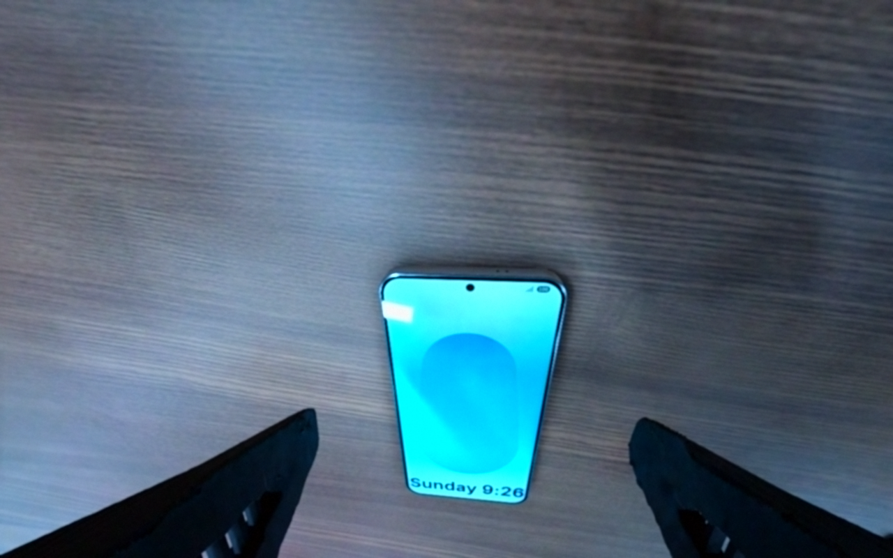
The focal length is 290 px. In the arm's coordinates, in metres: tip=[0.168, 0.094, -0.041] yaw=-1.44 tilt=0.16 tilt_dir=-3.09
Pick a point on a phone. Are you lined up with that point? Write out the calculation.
Phone: pixel (498, 347)
Where the gripper would land: (469, 353)
Error right in the image ≈ 0.012 m
Error up in the image ≈ 0.005 m
Image right, in the arm's axes = (cos(yaw), sin(yaw)) = (cos(-1.44), sin(-1.44)) = (0.130, -0.991)
Image up, in the arm's axes = (-sin(yaw), cos(yaw)) = (0.991, 0.130)
Move = error right × image right + error up × image up = 0.012 × (0.130, -0.991) + 0.005 × (0.991, 0.130) = (0.007, -0.011) m
Target = tip + move = (0.168, 0.094) + (0.007, -0.011) = (0.175, 0.083) m
Distance to move = √(0.007² + (-0.011)²) = 0.013 m
Lined up (within 0.02 m)? 0.013 < 0.02, so yes
